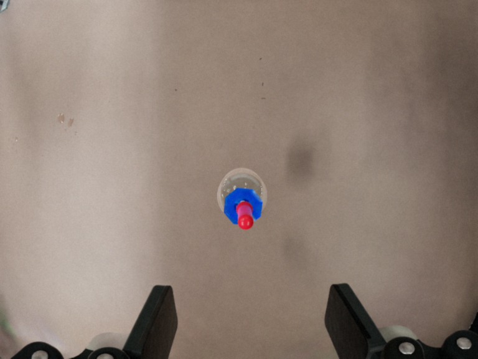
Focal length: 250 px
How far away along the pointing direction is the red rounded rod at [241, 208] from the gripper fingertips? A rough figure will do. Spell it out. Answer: Thirteen centimetres
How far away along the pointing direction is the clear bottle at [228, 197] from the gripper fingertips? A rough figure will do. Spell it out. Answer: Fourteen centimetres
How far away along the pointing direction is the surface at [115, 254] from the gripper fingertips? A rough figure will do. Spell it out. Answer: Twenty-five centimetres
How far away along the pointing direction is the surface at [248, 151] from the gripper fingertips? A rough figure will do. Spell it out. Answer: Twenty-five centimetres
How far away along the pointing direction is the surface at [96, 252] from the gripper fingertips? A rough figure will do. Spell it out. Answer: Twenty-five centimetres
